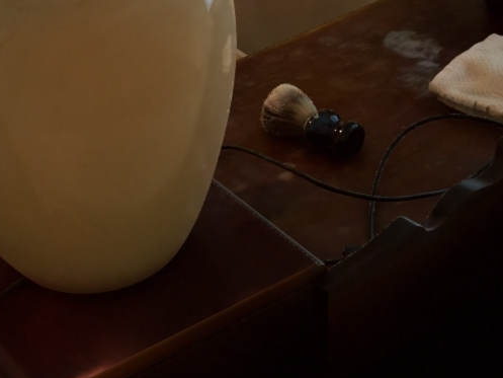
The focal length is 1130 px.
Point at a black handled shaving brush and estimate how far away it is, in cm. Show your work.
Location: (291, 111)
Opposite edges: (264, 103), (364, 138)
Size in the image = sqrt((364 - 264)^2 + (138 - 103)^2) = 106 px
Actual size: about 10.8 cm
Distance = focal length * actual size / size in the image = 1130 * 10.8 / 106 = 115.1 cm
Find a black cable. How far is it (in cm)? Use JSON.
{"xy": [333, 190], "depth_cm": 99.7}
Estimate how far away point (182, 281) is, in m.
0.816
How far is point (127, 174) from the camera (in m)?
0.698
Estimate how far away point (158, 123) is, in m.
0.683
